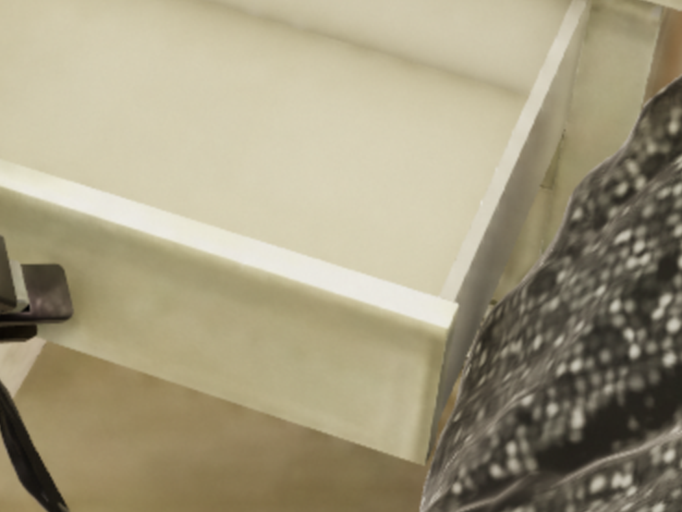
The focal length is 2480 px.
pixel (398, 24) depth value = 105 cm.
depth of pixel (368, 403) = 91 cm.
pixel (326, 289) depth from viewpoint = 87 cm.
viewer distance to pixel (483, 24) = 103 cm.
pixel (115, 402) depth (from camera) = 153 cm.
pixel (219, 170) depth value = 101 cm.
